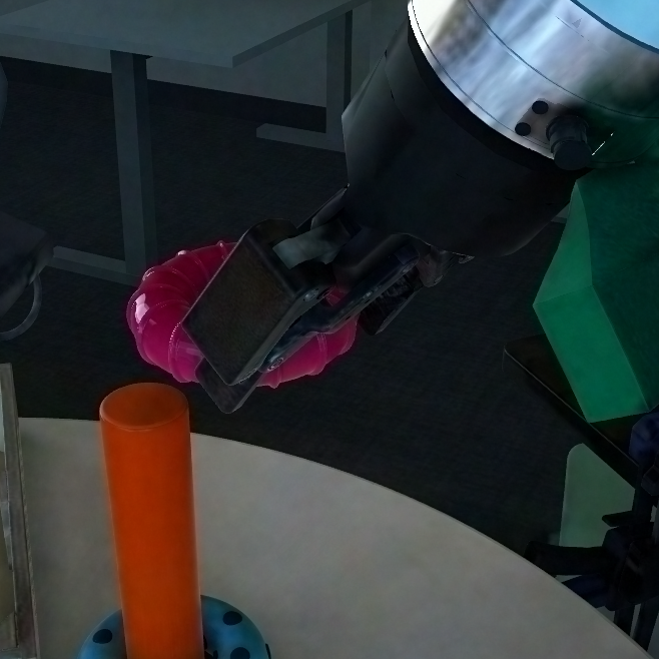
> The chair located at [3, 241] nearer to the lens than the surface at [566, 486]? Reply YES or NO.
NO
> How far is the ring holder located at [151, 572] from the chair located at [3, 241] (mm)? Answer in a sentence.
The ring holder located at [151, 572] and the chair located at [3, 241] sit about 1492 millimeters from each other.
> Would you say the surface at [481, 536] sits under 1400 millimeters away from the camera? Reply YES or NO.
YES
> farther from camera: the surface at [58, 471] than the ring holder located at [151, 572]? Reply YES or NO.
YES
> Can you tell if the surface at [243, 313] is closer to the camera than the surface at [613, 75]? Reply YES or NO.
NO
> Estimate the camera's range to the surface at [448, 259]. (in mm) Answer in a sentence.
Relative to the camera, the surface at [448, 259] sits at a depth of 448 millimeters.
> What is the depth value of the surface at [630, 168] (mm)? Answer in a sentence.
From the viewpoint of this photo, the surface at [630, 168] is 359 millimeters away.
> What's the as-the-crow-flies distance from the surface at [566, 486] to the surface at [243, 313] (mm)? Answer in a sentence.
A straight line from the surface at [566, 486] to the surface at [243, 313] would be 1376 millimeters long.
